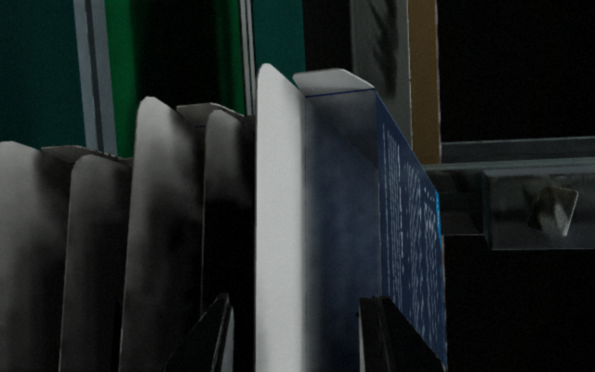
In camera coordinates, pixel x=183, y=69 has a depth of 56.8 centimetres.
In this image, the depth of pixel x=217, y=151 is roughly 12.9 centimetres.
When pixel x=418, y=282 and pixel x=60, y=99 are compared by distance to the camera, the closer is pixel x=418, y=282.
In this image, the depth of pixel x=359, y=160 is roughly 19.0 centimetres.
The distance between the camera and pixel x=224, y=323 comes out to 9.6 centimetres.
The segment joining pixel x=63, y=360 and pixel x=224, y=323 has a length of 5.0 centimetres.
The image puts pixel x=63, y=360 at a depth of 12.7 centimetres.
